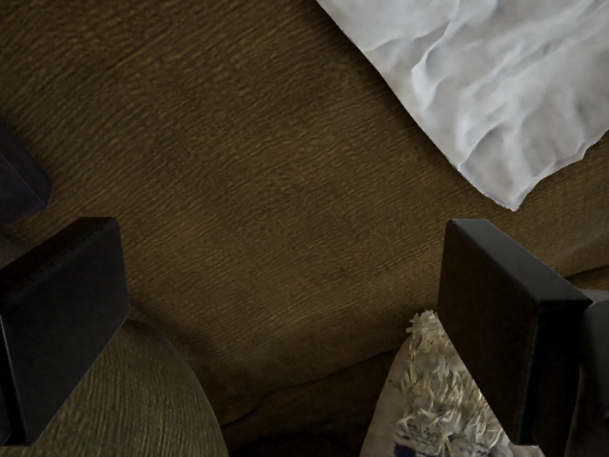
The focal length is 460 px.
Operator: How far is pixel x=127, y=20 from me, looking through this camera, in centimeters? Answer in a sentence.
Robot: The distance between the lens and pixel x=127, y=20 is 19.9 cm.
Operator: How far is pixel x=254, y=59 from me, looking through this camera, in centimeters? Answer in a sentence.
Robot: The distance between the lens and pixel x=254, y=59 is 22.2 cm.
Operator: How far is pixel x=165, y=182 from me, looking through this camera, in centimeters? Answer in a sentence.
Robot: The distance between the lens and pixel x=165, y=182 is 26.0 cm.
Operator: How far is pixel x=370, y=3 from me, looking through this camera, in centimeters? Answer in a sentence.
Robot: The distance between the lens and pixel x=370, y=3 is 19.2 cm.
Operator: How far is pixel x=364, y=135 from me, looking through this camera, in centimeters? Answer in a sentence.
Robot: The distance between the lens and pixel x=364, y=135 is 25.7 cm.
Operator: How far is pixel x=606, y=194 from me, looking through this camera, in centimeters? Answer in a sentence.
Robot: The distance between the lens and pixel x=606, y=194 is 32.3 cm.
